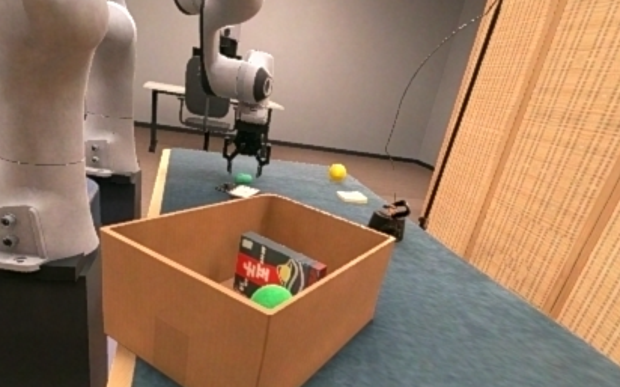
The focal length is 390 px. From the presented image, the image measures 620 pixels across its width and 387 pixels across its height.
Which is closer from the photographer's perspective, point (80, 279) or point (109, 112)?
point (80, 279)

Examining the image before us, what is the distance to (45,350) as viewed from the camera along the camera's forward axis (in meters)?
0.563

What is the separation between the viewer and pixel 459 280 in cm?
79.6

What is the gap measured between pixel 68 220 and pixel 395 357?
50.3cm

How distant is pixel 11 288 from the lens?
1.720 ft

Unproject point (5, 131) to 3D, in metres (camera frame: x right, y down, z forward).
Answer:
(-0.392, -0.077, 0.490)

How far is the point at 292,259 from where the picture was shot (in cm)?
51.6

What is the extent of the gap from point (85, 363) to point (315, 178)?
1000 mm

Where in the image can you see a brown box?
(182, 298)

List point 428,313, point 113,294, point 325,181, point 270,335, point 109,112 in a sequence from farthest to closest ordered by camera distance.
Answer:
point 325,181
point 109,112
point 428,313
point 113,294
point 270,335

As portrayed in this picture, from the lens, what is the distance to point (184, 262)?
1.682 feet

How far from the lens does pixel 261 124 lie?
3.591ft

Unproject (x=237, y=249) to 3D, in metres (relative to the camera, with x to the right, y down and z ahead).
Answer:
(-0.118, 0.092, 0.606)

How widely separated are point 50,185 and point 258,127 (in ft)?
2.058

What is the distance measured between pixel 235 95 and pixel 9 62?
598mm

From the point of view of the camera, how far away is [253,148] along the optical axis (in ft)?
3.801

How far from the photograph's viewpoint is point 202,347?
0.352 m

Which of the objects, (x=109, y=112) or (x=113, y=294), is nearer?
(x=113, y=294)
